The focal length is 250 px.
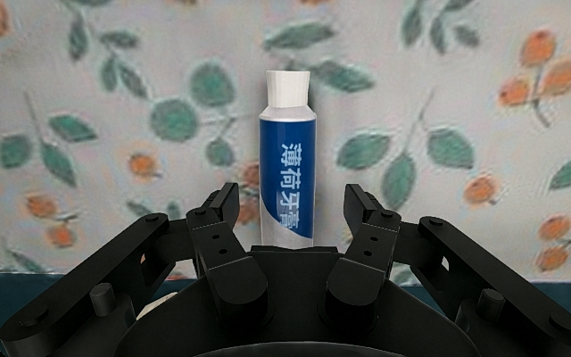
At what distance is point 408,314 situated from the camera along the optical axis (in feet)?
0.203

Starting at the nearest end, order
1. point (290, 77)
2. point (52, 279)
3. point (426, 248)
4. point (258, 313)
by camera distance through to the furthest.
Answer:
point (258, 313)
point (426, 248)
point (290, 77)
point (52, 279)

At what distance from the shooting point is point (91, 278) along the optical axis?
0.071 meters

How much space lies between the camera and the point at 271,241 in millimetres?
182

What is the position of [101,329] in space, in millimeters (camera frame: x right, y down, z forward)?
(-48, 39, 64)

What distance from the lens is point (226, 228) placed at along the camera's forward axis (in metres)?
0.088

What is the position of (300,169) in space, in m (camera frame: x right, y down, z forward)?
(0.009, -0.006, 0.156)

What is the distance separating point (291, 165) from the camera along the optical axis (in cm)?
15.3

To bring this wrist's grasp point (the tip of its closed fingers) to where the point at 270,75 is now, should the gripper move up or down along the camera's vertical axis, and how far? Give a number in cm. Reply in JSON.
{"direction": "up", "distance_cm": 7.1}

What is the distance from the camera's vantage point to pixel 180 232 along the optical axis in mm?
104

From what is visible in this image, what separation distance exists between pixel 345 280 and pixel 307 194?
0.106m

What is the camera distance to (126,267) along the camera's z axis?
0.265 ft

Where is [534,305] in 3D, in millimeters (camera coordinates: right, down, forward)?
(64, 33, 63)

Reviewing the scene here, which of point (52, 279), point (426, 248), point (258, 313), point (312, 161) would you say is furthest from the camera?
point (52, 279)

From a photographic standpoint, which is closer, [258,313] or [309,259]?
[258,313]

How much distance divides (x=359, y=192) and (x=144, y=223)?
0.105 meters

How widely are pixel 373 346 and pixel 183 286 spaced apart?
22.2 centimetres

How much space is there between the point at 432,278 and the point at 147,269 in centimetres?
11.7

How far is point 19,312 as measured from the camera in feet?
0.198

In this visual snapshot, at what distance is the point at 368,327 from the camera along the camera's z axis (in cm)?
5.7

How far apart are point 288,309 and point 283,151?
0.328 ft

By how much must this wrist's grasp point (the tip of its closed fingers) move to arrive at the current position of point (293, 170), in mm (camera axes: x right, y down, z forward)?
(1, -17, 0)

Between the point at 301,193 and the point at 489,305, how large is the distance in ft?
0.359

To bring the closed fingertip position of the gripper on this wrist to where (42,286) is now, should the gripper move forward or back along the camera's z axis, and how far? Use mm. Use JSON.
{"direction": "forward", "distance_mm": 79}

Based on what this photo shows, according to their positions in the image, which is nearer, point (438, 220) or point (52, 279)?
point (438, 220)

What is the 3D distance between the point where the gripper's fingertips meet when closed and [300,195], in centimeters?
1.1

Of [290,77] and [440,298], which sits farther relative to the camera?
[290,77]
